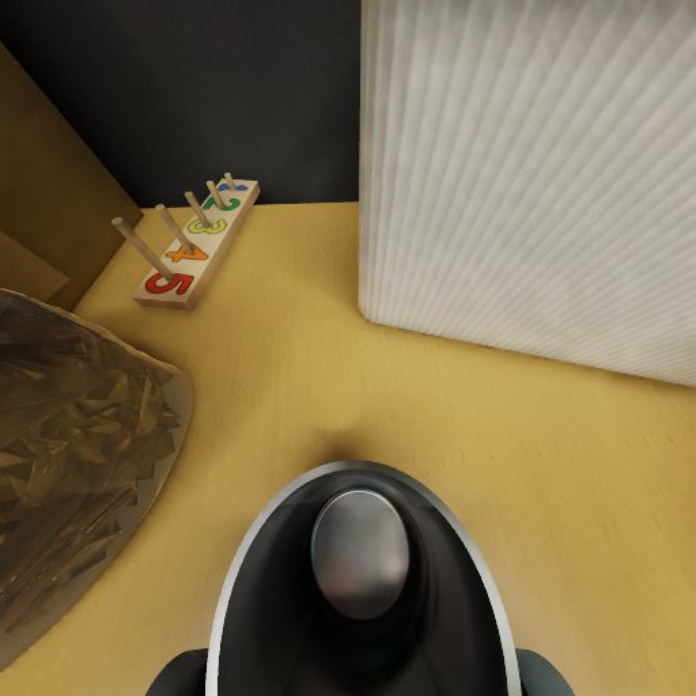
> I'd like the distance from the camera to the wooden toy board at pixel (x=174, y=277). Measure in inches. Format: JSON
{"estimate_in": 7.7}
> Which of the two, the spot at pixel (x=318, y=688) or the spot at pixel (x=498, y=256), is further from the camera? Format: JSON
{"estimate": "spot at pixel (x=498, y=256)"}
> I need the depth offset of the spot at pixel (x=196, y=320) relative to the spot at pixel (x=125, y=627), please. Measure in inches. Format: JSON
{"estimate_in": 3.4}
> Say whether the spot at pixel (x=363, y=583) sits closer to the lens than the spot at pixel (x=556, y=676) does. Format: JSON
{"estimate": false}
